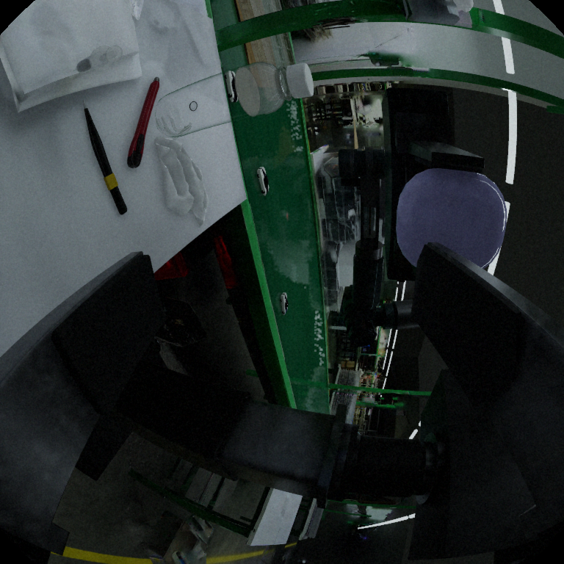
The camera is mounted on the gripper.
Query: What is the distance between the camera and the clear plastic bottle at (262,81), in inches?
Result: 7.7 inches
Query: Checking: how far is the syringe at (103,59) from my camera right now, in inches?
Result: 3.4 inches
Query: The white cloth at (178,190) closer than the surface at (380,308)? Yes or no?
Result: yes
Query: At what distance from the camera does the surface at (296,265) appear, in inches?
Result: 37.3 inches
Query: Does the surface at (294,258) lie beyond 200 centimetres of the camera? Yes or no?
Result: no
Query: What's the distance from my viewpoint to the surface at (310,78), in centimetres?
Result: 20.8 centimetres
